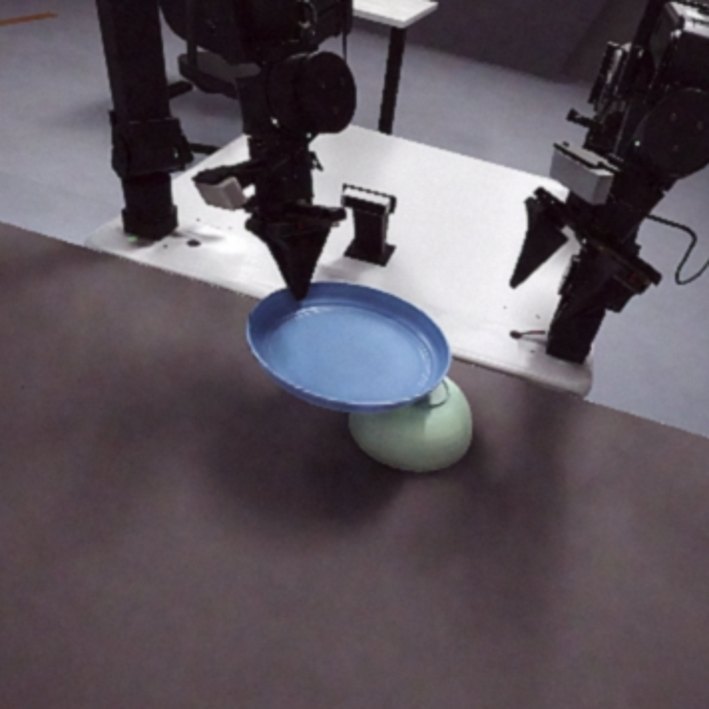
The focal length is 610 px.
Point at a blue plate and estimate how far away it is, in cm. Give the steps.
Location: (307, 355)
Opposite edges: (247, 322), (447, 372)
Apparent size = sqrt((447 - 247)^2 + (372 - 322)^2) = 206 px
True size ≈ 19.7 cm
Distance = focal length * true size / apparent size = 610 * 19.7 / 206 = 58.3 cm
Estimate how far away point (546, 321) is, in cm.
87.6
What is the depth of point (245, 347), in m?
0.711
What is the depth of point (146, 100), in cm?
71.6
